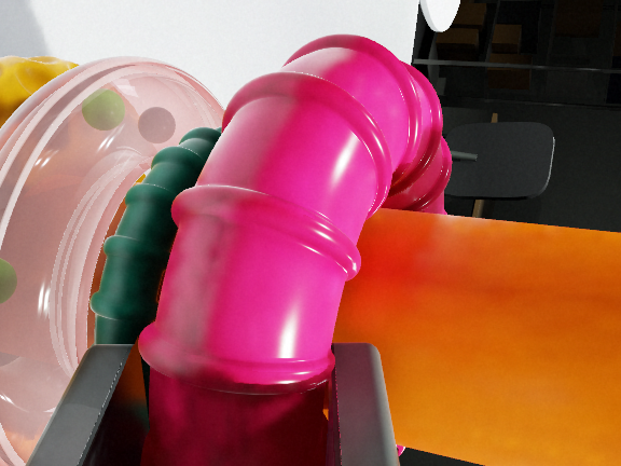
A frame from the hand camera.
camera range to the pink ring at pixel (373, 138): 4 inches.
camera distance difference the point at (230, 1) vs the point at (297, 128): 9 inches.
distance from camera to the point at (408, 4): 26 inches.
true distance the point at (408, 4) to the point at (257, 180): 24 inches.
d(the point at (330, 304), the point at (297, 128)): 1 inch.
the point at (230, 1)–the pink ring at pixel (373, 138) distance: 10 inches.
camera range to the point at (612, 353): 4 inches.
